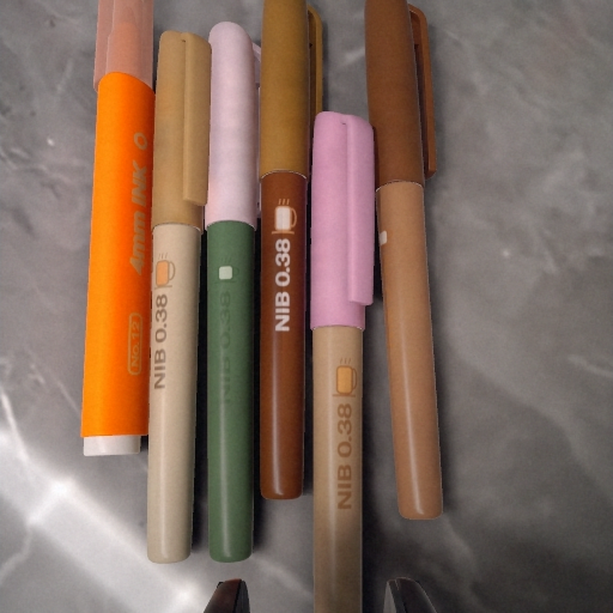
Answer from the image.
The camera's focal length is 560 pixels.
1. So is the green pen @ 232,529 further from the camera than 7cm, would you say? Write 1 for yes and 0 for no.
1
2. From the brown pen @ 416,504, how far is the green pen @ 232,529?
4.1cm
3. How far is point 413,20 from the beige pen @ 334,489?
12.6cm
